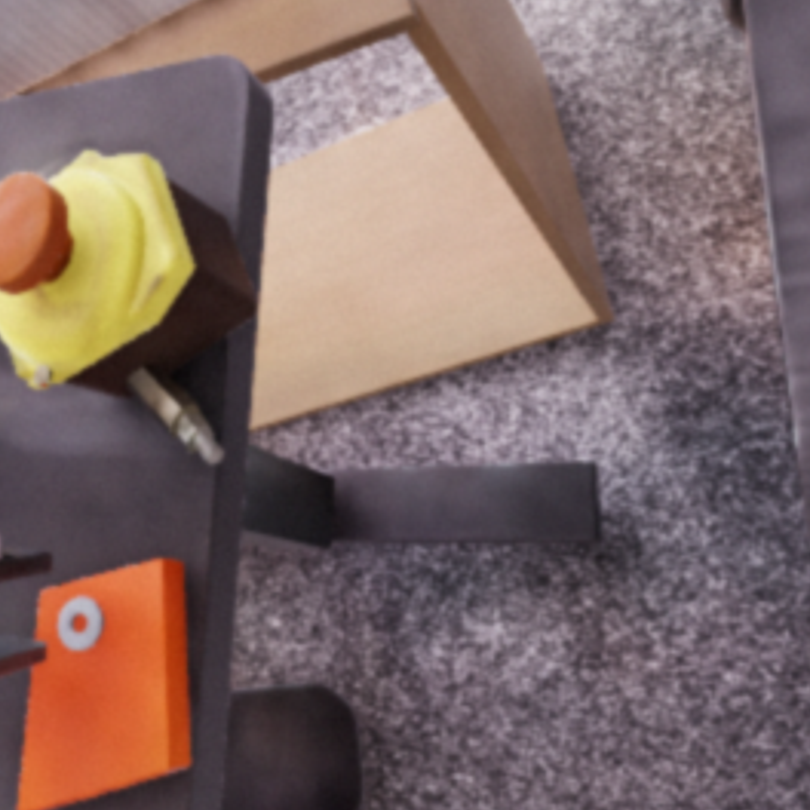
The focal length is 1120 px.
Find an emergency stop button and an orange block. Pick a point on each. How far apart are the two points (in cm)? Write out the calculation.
Emergency stop button: pixel (108, 250), depth ≈ 37.4 cm
Orange block: pixel (121, 710), depth ≈ 40.2 cm
Offset across the image ≈ 16.2 cm
Depth offset = 40.2 - 37.4 = 2.8 cm
Distance = sqrt(offset across the image^2 + depth offset^2) = sqrt(16.2^2 + 2.8^2) = 16.4 cm
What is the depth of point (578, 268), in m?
1.036
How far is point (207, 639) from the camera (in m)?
0.417
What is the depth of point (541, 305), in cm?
120.6
